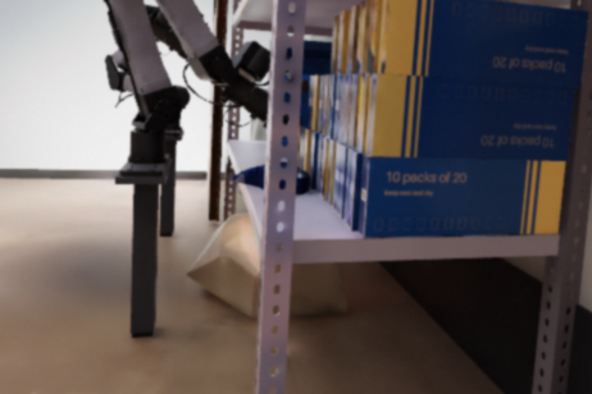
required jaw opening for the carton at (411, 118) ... 10 cm
